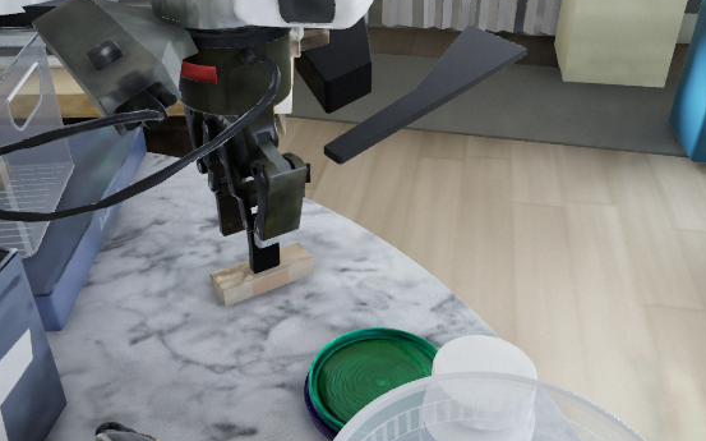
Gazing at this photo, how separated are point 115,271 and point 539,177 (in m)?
1.810

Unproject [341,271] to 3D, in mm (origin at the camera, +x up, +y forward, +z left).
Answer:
(-40, 519, 9)

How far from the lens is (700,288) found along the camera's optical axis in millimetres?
1674

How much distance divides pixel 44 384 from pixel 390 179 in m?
1.787

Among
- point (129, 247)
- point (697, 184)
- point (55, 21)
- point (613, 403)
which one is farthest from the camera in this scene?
point (697, 184)

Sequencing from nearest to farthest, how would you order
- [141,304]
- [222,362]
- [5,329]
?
[5,329] → [222,362] → [141,304]

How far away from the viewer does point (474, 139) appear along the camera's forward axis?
236.1cm

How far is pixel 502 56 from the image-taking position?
1328 mm

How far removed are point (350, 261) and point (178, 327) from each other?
143mm

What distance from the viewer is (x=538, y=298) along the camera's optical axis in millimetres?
1641

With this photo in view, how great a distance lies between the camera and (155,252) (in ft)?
1.772

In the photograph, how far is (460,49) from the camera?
1366 mm

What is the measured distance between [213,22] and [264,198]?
0.106 meters

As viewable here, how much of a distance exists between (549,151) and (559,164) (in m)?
0.092

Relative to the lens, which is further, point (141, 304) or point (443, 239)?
point (443, 239)

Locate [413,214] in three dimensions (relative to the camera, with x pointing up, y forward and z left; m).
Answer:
(0.019, 1.959, -0.177)

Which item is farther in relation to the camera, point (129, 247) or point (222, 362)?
point (129, 247)

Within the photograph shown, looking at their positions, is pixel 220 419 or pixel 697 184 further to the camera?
pixel 697 184

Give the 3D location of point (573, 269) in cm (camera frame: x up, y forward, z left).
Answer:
(-12.6, 173.9, -57.6)

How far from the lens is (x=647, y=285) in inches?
66.24

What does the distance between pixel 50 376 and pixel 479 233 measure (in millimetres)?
1583

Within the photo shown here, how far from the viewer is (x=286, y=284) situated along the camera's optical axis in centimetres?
50.6

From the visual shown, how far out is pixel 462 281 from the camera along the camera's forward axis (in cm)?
169.5
